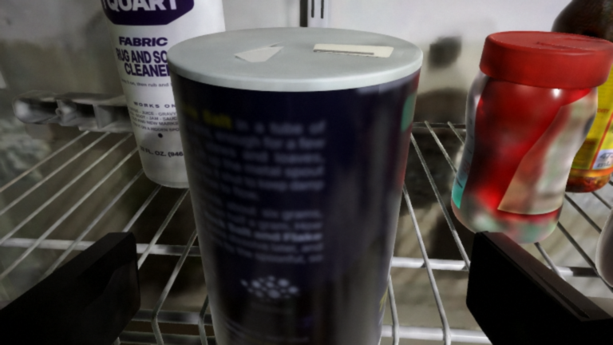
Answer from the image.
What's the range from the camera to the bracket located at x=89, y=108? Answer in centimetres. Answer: 44.0 cm
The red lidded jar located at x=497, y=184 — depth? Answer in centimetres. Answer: 22.5 cm
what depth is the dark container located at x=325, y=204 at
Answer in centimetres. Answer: 11.3 cm
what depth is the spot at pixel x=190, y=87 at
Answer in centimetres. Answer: 10.6 cm
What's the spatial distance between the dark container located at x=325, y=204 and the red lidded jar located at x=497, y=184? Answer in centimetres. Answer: 15.5 cm
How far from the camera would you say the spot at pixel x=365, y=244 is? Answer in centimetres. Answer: 12.8 cm
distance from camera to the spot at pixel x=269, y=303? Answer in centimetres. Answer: 13.3 cm
